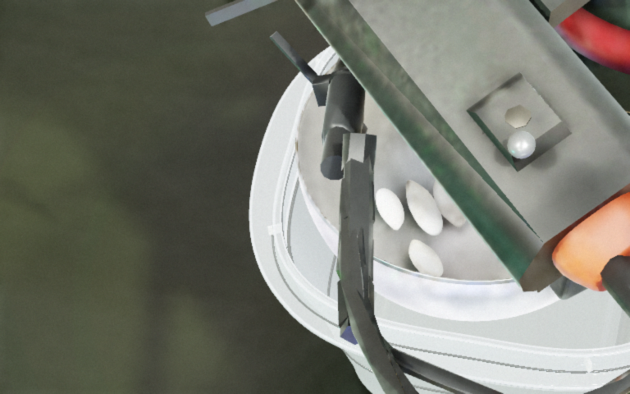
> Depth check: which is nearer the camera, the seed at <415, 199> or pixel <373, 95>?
pixel <373, 95>
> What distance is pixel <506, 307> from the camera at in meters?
roughly 0.665 m
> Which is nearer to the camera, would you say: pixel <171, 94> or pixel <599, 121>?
pixel <599, 121>
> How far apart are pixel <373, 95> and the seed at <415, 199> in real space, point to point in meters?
roughly 0.251 m
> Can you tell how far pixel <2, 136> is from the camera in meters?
roughly 0.834 m
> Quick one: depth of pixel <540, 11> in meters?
roughly 0.492 m
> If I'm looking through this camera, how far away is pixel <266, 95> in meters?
roughly 0.844 m
